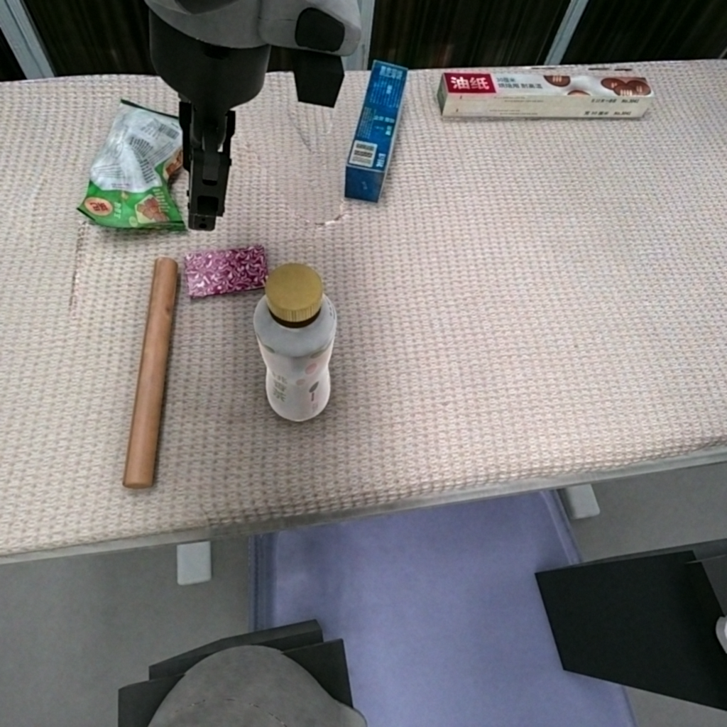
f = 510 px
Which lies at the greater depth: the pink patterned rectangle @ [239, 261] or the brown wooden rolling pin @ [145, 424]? The pink patterned rectangle
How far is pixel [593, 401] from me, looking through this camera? 0.548 m
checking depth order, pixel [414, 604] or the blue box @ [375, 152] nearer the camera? The blue box @ [375, 152]
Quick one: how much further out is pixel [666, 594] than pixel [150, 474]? 0.082 m
